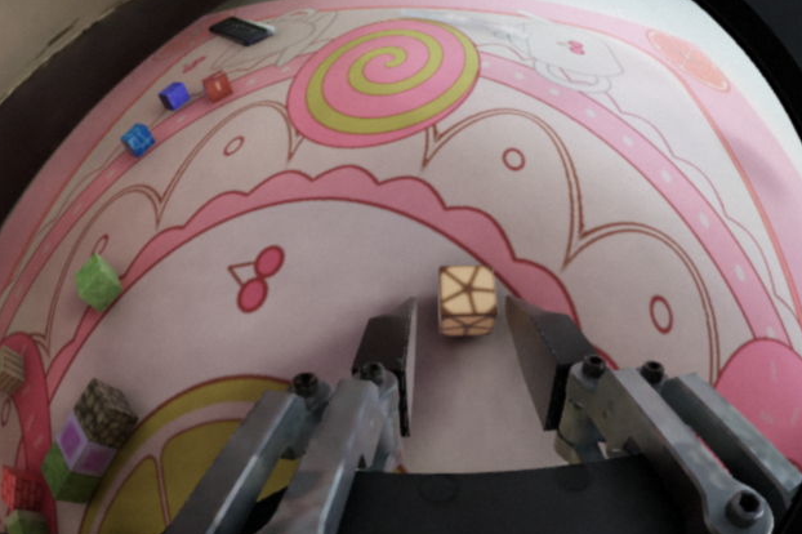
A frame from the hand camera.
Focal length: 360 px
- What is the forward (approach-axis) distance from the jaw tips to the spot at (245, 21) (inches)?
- about 11.4 inches
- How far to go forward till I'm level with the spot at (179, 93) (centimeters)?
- about 14.9 centimeters
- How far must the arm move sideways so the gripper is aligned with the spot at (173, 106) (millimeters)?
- left by 235 millimeters
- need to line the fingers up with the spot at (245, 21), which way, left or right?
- left
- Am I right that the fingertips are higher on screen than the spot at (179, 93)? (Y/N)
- N
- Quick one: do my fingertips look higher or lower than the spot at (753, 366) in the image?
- higher
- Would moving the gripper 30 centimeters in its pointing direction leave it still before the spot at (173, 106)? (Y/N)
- N
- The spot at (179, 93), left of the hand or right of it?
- left
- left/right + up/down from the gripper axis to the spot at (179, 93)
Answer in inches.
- left by 9.0 inches, up by 5.0 inches
